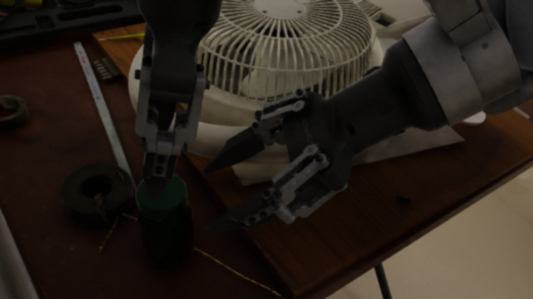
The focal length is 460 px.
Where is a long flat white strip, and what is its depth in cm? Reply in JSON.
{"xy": [95, 89], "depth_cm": 59.2}
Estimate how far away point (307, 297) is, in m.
0.421
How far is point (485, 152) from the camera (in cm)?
58.3
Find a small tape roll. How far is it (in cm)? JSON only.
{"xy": [9, 123], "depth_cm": 51.7}
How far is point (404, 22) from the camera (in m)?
0.559
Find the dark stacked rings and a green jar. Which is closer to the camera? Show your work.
Dark stacked rings: at (112, 201), depth ≈ 44.9 cm
Green jar: at (169, 249), depth ≈ 40.0 cm
Compare the depths: 40.0 < 44.9
Answer: green jar
